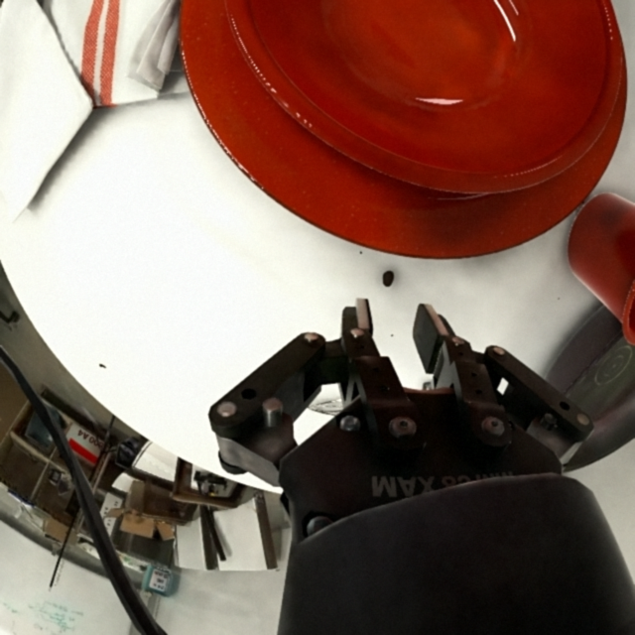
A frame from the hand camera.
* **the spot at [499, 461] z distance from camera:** 6.9 cm
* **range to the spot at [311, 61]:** 10.2 cm
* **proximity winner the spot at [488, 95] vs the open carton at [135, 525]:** The spot at [488, 95]
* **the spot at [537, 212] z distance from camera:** 14.4 cm
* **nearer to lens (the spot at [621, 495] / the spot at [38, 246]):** The spot at [38, 246]
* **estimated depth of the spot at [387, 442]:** 6.8 cm
